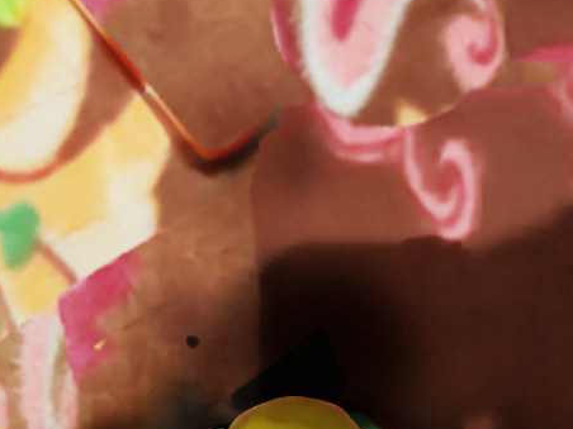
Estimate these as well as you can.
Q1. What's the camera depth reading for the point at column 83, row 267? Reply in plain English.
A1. 0.20 meters.

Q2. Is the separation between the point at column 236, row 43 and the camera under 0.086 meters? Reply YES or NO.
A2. NO

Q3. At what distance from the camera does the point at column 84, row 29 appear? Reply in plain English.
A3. Roughly 0.20 meters.

